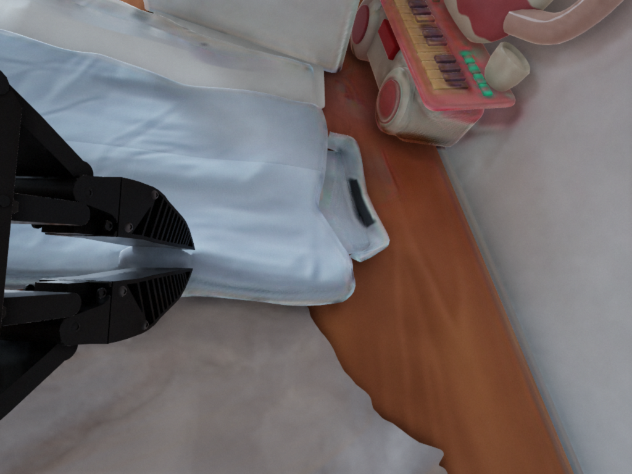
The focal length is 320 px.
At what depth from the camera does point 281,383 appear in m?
0.226

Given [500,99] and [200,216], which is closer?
[200,216]

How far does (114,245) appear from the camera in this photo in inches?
6.96

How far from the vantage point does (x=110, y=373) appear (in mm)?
194

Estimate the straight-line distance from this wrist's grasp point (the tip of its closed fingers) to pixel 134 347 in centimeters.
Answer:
7.1

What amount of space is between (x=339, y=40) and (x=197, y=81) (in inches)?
6.78

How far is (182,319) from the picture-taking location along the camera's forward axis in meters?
0.219

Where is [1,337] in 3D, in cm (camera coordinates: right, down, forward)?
(-9.5, 3.0, 9.7)

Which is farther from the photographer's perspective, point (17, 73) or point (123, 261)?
point (17, 73)

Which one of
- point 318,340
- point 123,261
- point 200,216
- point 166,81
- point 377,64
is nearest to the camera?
point 123,261

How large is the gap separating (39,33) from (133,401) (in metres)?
0.315

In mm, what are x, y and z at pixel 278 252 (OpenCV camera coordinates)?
(-26, 11, 224)

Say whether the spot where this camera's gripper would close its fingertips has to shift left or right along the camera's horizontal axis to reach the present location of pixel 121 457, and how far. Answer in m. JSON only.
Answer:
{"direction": "left", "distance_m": 0.031}

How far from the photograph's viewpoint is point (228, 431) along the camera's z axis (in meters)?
0.206

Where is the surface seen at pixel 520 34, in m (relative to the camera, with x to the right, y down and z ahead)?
(0.190, -0.189, 0.299)

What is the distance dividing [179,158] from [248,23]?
0.224 metres

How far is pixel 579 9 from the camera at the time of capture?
25.0 centimetres

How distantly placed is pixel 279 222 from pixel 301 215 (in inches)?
0.74

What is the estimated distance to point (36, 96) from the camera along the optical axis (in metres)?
0.235

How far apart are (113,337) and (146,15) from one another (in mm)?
356

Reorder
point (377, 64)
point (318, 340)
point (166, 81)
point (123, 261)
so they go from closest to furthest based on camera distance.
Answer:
point (123, 261) → point (318, 340) → point (166, 81) → point (377, 64)

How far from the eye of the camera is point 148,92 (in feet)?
0.905

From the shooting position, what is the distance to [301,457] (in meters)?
0.212

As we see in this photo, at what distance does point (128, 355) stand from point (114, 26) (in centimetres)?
31.0

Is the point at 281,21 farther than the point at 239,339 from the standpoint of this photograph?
Yes

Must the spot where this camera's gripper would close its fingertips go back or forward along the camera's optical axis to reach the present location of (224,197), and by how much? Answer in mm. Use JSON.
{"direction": "forward", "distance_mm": 61}

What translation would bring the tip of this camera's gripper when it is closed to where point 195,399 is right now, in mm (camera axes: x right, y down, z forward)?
(2, 94, 31)
